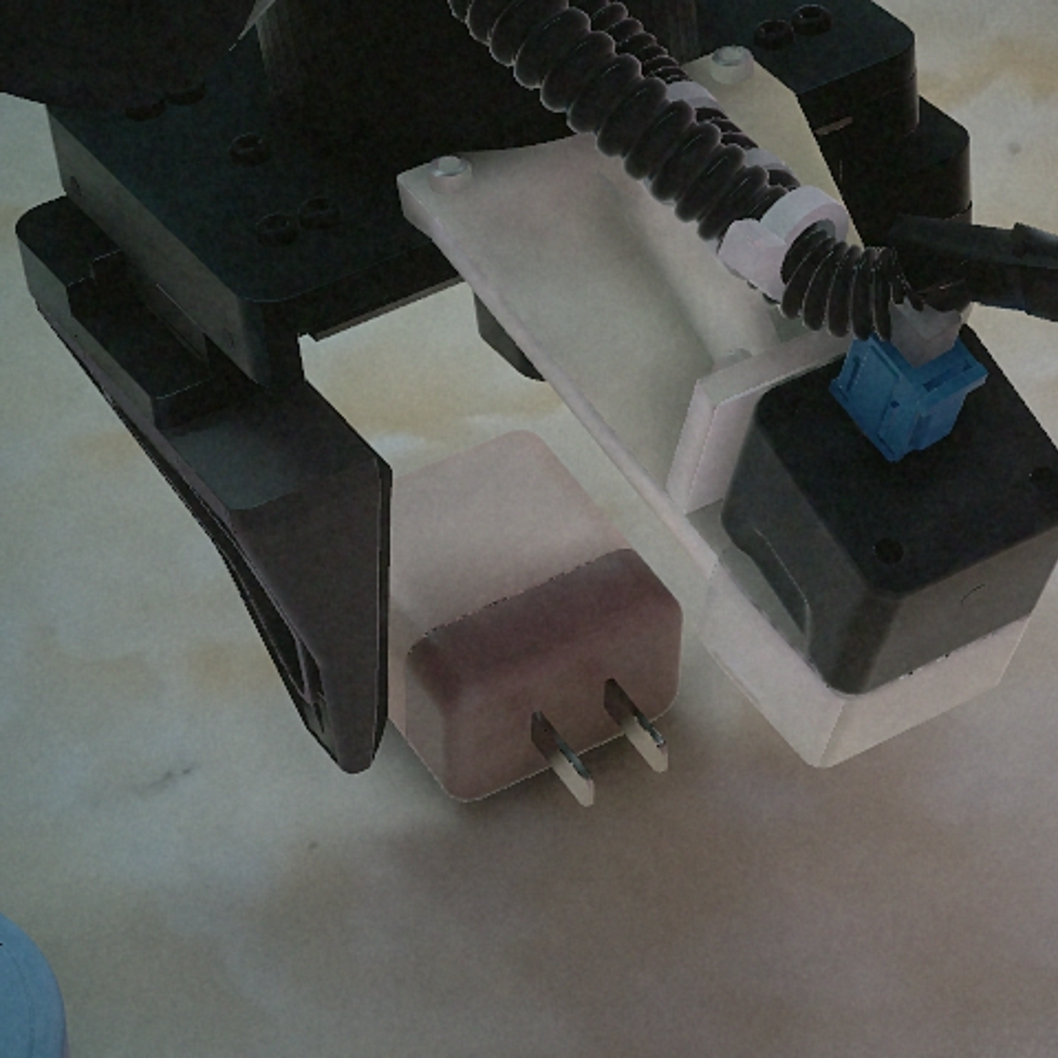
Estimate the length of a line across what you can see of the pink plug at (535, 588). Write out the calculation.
Actual size ≈ 5.4 cm
Endpoints: (532, 775), (539, 436)
Apparent size = √((539 - 532)² + (775 - 436)²) = 339 px
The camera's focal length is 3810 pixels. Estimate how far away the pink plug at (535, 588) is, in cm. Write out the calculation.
Depth = focal length · actual size / apparent size = 3810 · 5.4 / 339 = 60.7 cm
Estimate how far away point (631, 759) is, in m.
0.581
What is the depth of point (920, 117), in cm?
52.7
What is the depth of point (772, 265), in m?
0.421
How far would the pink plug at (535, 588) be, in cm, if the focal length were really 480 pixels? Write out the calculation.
Depth = focal length · actual size / apparent size = 480 · 5.4 / 339 = 7.6 cm
